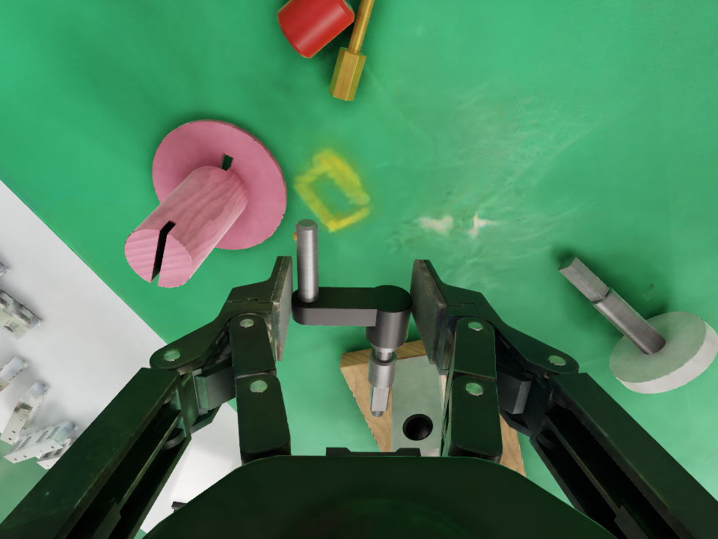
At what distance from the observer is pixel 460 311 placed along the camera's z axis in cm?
12.5

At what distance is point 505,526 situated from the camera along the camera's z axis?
0.064 metres

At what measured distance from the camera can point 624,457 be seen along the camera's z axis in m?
0.080

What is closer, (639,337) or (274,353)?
(274,353)

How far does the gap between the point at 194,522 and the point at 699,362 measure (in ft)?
0.732

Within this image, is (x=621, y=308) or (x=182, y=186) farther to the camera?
(x=621, y=308)

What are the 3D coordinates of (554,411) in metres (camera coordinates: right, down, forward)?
(0.047, 0.035, 0.104)

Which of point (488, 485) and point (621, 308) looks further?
point (621, 308)

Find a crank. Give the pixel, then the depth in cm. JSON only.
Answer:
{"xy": [336, 304], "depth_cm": 15.9}

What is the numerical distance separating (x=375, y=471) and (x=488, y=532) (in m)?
0.019

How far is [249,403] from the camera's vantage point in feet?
0.287

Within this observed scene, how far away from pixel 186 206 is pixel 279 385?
103mm

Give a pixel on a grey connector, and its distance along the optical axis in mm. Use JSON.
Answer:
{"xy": [13, 324], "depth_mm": 427}

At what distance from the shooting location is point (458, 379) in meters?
0.098

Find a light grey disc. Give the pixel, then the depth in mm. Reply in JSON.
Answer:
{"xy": [674, 355], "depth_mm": 204}

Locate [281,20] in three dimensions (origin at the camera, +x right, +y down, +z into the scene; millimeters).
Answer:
(-29, -93, 153)

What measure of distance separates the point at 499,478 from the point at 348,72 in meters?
0.154

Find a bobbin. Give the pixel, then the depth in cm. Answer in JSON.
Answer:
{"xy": [243, 194], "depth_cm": 20.3}

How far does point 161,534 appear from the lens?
0.059 meters

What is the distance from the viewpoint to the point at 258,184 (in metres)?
0.206

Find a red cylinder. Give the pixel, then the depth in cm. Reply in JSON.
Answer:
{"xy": [311, 27], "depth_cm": 15.2}

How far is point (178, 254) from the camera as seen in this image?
15.4cm
